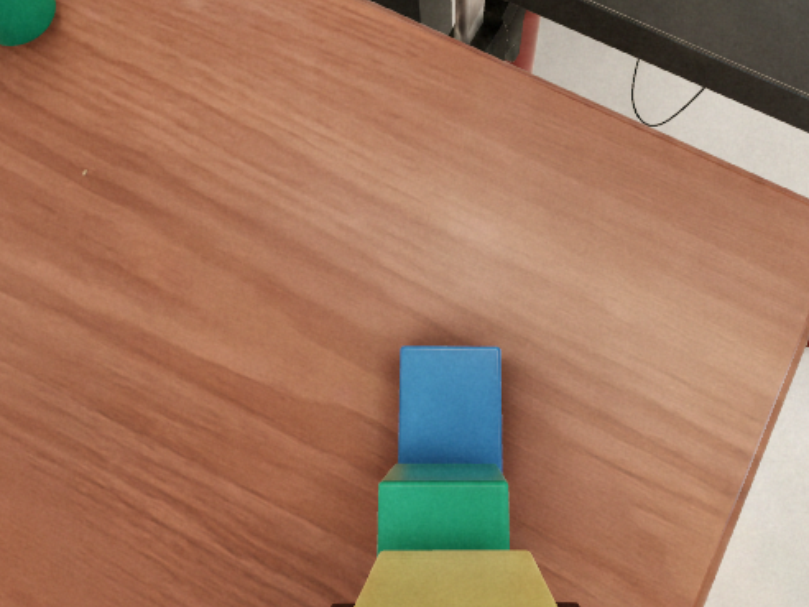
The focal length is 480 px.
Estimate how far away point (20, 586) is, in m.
0.145
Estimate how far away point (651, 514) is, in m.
0.148
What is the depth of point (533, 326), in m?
0.157
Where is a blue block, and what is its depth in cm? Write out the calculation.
Location: (453, 433)
Opposite edges: (399, 409), (501, 409)
Size in the image = 501 - 399 = 102 px
True size ≈ 2.9 cm
Distance from the camera = focal length · true size / size in the image = 480 · 2.9 / 102 = 13.6 cm
